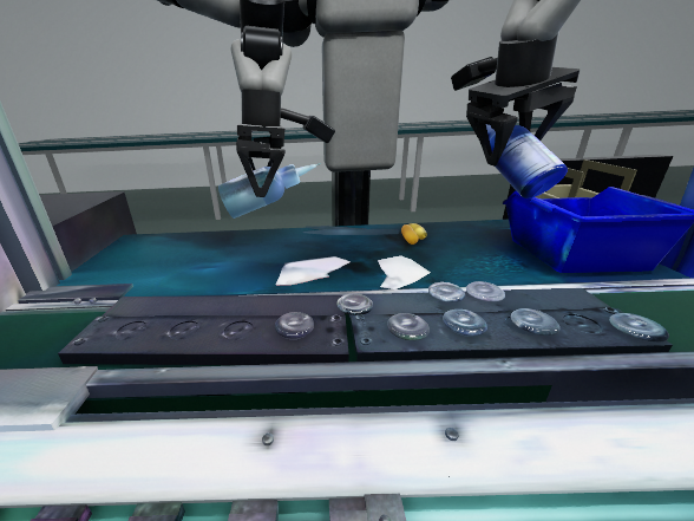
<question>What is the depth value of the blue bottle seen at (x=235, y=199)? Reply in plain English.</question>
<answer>Roughly 45.7 cm.</answer>
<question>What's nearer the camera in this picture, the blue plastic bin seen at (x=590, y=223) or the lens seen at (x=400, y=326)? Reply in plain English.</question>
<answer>The lens is in front.</answer>
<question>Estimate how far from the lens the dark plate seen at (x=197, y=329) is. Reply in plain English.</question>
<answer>30.0 cm from the camera.</answer>
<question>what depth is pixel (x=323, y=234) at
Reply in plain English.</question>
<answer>It's 56.6 cm away.</answer>
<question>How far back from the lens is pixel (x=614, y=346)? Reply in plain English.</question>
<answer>Roughly 30.3 cm.</answer>
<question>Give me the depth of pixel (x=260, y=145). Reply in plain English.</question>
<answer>Its depth is about 41.5 cm.</answer>
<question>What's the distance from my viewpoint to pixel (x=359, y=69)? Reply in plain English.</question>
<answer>It's about 65.8 cm away.</answer>
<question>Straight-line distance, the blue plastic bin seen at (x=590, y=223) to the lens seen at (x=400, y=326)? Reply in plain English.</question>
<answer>Around 28.0 cm.</answer>
